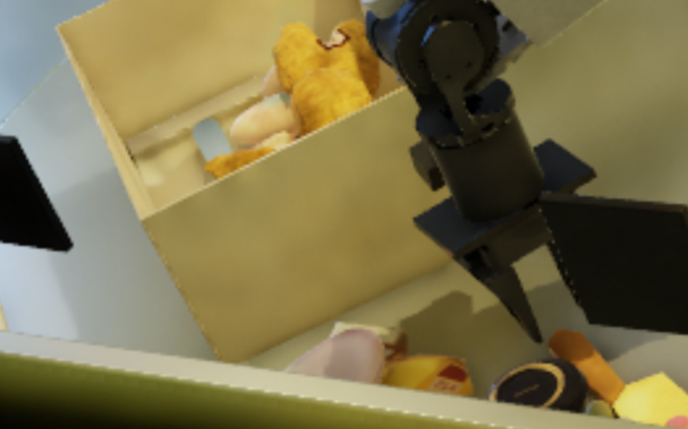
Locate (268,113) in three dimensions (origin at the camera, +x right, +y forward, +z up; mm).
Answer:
(-55, 2091, 72)

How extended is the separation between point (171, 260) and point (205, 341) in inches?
4.51

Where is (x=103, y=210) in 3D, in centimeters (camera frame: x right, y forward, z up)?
(-18.1, 218.8, 0.3)

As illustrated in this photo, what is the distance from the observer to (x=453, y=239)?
1.760 m

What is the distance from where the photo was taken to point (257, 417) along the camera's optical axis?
1.781 metres

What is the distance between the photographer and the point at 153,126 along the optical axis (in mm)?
2182

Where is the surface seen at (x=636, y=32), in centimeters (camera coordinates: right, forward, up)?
(21.4, 212.1, 13.3)

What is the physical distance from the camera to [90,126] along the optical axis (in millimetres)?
2296

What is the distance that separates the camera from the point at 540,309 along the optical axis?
6.213 feet

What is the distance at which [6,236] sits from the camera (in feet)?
5.849

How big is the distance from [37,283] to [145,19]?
0.210 m

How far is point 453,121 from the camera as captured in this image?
1742 millimetres

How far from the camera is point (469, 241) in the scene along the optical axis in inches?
68.87

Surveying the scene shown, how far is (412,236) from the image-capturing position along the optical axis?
1952 mm
